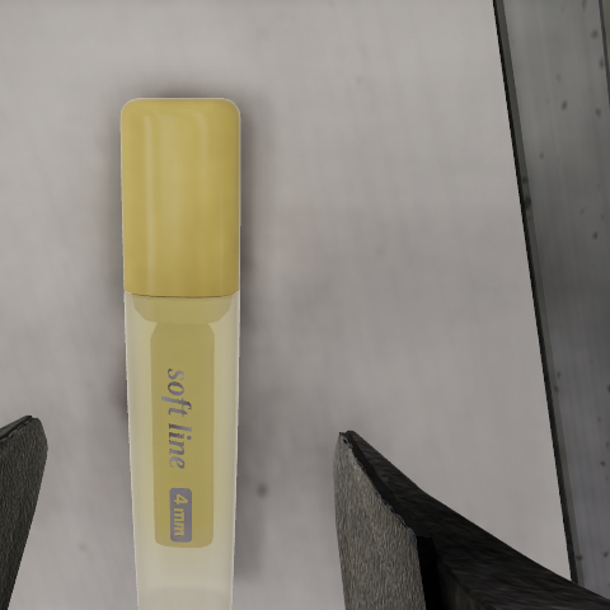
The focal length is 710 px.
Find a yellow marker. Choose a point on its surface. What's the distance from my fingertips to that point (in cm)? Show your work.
Where the fingertips would meet: at (184, 408), depth ~ 14.1 cm
Yellow marker: at (200, 369), depth ~ 15.1 cm
Forward = object depth - fingertip depth = 15.1 - 14.1 = 1.0 cm
Right of the fingertips ~ 0.3 cm
Down from the fingertips ~ -0.7 cm
Straight-line distance = sqrt(forward**2 + right**2 + down**2) = sqrt(1.0**2 + 0.3**2 + (-0.7)**2) = 1.3 cm
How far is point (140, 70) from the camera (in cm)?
15.0
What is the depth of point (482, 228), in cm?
15.7
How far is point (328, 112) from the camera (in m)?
0.151
